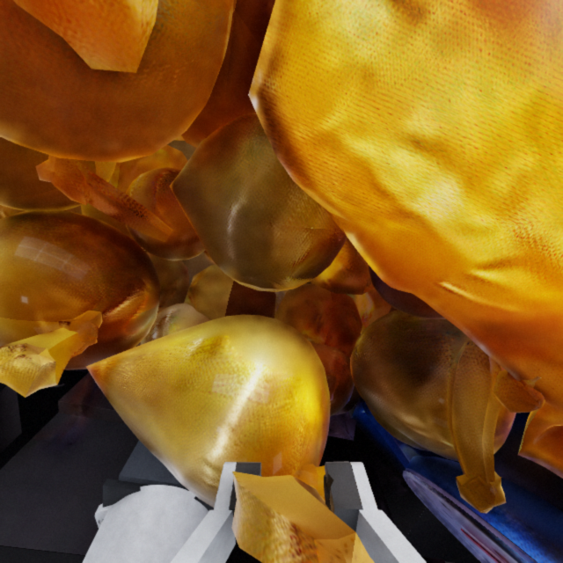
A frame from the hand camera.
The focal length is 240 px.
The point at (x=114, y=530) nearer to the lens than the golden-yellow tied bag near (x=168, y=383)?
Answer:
no
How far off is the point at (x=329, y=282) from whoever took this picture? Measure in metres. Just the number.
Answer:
0.25
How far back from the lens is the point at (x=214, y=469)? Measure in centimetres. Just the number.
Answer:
11
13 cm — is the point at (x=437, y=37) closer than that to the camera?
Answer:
yes
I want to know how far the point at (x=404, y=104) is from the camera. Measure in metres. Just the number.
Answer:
0.07
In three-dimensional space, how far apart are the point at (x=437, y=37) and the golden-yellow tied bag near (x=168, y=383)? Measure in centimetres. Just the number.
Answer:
17
